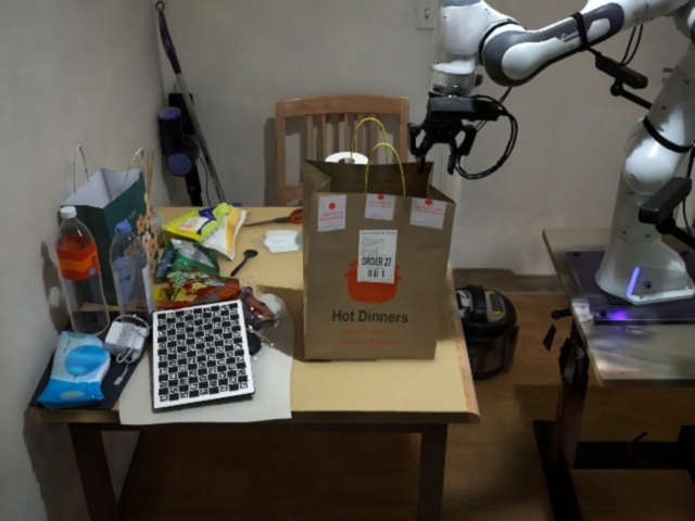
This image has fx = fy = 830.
The clear bottle at pixel (87, 297) lies at roughly 1.8 m from the camera.
The scene depth at the wooden chair at pixel (384, 106) is 2.9 m.
The distance from the camera to the stick vacuum at pixel (177, 130) is 2.8 m.
Straight-line distance, the brown bag at pixel (379, 198) to the clear bottle at pixel (87, 297): 0.7 m.
Along the camera's viewing axis, the blue wipes packet at pixel (70, 365) is 1.7 m out.
